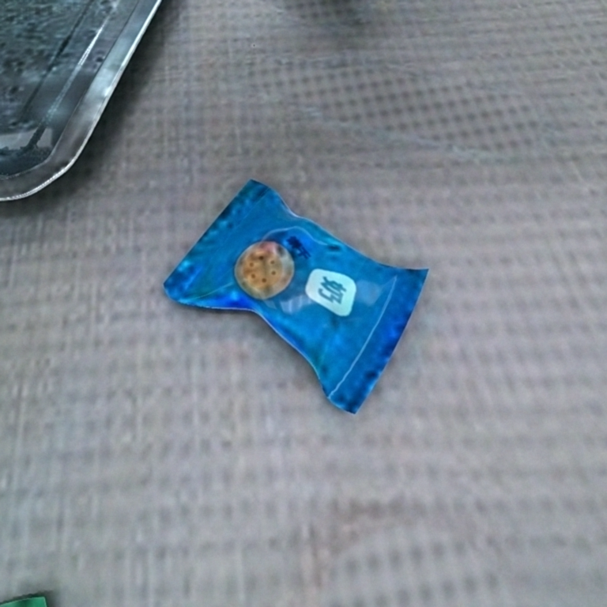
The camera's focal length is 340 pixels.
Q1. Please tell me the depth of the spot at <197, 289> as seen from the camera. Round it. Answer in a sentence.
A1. The estimated depth of the spot at <197, 289> from the camera is 15 cm.

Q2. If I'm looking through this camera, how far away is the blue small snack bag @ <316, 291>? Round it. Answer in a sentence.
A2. The camera is separated from the blue small snack bag @ <316, 291> by 14 cm.

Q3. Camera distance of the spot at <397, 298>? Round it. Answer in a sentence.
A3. The depth of the spot at <397, 298> is 15 cm.

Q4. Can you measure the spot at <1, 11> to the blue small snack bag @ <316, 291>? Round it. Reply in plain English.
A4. Straight-line distance, the spot at <1, 11> to the blue small snack bag @ <316, 291>: 30 cm.

